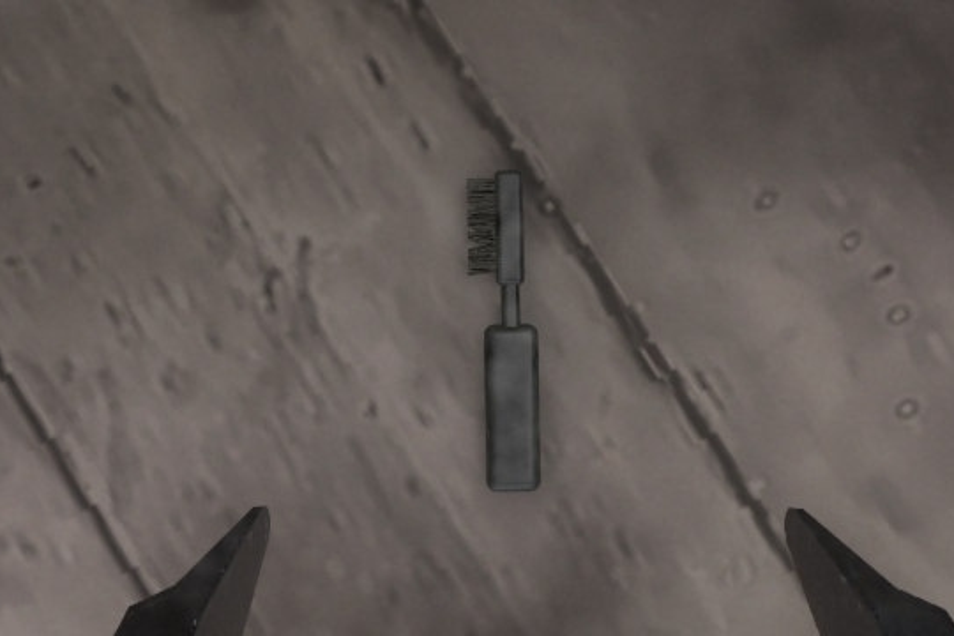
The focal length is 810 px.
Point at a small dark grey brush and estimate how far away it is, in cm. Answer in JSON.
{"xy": [506, 354], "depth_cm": 25.0}
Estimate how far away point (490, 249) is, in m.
0.257
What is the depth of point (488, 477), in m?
0.250
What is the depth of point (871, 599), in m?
0.127
